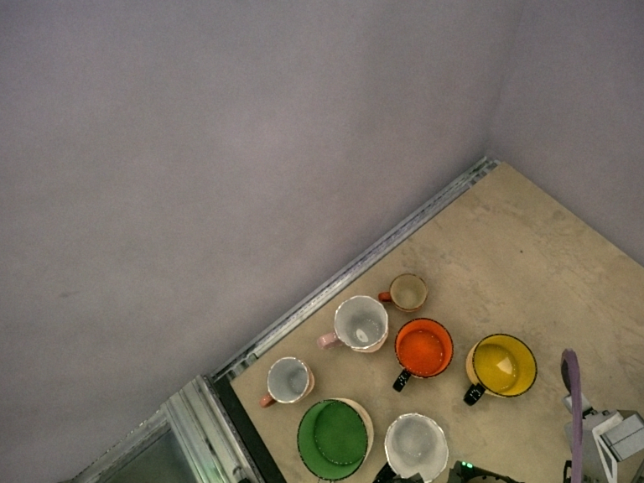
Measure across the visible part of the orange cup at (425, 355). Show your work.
True size ≈ 8.7 cm
Endpoints: (395, 354), (452, 357)
Size in pixels = √((452 − 395)² + (357 − 354)²) = 57 px
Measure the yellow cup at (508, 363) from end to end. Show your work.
True size ≈ 10.4 cm
Endpoints: (467, 373), (534, 358)
Size in pixels = √((534 − 467)² + (373 − 358)²) = 69 px
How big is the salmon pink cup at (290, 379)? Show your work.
True size ≈ 7.4 cm
Endpoints: (266, 384), (312, 375)
Size in pixels = √((312 − 266)² + (384 − 375)²) = 47 px
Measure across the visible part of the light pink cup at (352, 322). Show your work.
True size ≈ 8.1 cm
Endpoints: (351, 348), (355, 296)
Size in pixels = √((355 − 351)² + (348 − 296)²) = 52 px
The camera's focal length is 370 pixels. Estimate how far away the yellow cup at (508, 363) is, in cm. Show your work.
Depth = focal length × true size / size in pixels = 370 × 10.4 / 69 = 55.8 cm
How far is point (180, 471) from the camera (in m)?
0.642
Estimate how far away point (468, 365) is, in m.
0.586
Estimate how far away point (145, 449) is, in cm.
67.1
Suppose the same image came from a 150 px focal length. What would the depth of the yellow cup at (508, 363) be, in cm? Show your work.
Depth = focal length × true size / size in pixels = 150 × 10.4 / 69 = 22.6 cm
